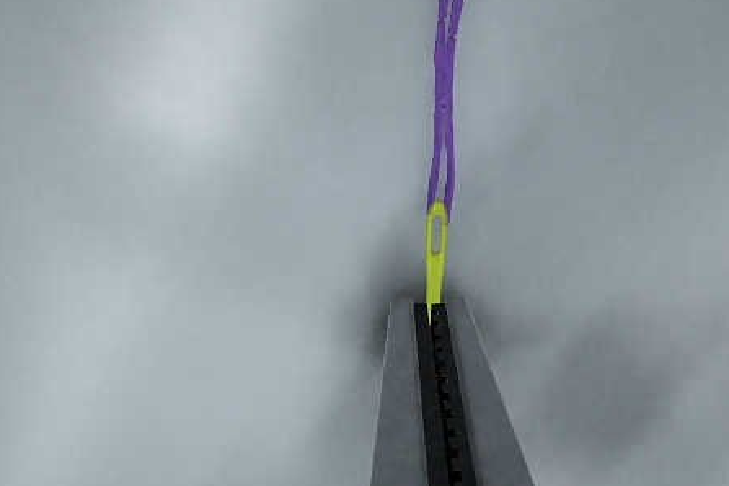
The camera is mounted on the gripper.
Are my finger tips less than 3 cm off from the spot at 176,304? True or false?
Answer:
false
